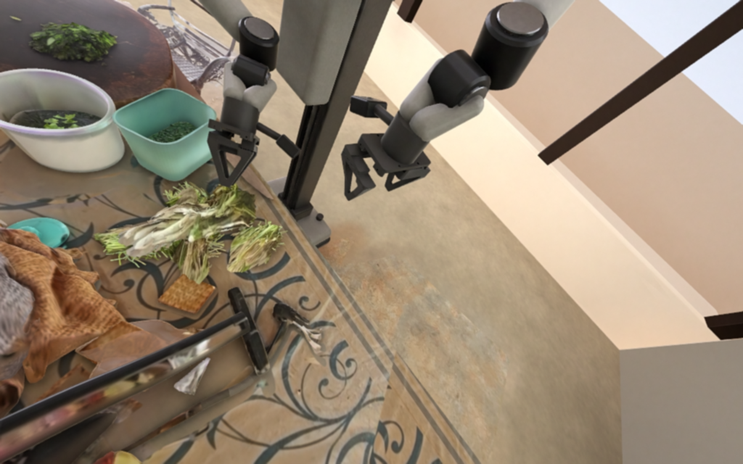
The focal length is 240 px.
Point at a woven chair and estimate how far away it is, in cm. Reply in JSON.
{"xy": [204, 75], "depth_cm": 143.4}
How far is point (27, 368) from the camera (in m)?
0.296
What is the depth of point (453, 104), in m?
0.268
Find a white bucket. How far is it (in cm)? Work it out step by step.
Location: (57, 151)
Endpoints: (62, 72), (62, 170)
Apparent size = 170 - 72 = 98 px
Actual size ≈ 17.2 cm
Distance from the camera = focal length * actual size / apparent size = 240 * 17.2 / 98 = 42.1 cm
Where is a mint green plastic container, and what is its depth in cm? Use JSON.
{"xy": [162, 106], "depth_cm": 49.8}
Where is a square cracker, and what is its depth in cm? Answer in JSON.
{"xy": [194, 294], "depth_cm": 43.0}
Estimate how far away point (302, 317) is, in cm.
48.0
